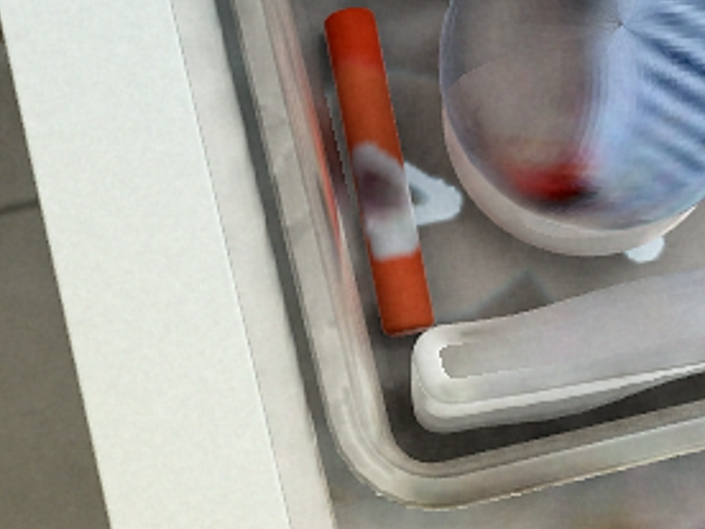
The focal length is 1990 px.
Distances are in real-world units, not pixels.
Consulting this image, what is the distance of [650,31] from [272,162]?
3.11 inches

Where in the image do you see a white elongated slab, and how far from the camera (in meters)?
(634, 325), 0.395 meters

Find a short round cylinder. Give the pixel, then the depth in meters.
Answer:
[576,16], 0.387 meters

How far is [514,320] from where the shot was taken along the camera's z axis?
15.65 inches

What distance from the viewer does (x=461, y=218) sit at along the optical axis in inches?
18.04

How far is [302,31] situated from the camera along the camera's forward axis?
0.465 meters

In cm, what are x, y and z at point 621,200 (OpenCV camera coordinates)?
(5.3, -1.3, 39.3)

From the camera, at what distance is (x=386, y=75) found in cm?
46.4

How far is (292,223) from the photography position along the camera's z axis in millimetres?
398

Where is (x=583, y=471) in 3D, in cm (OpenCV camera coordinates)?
(4.5, 4.1, 38.9)

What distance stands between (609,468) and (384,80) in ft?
0.371

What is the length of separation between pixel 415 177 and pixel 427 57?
29 millimetres

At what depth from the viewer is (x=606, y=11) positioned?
38.7cm

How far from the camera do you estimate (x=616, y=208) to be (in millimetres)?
396

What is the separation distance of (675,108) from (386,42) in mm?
100

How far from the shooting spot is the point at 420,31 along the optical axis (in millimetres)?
466

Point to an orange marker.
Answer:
(343, 37)
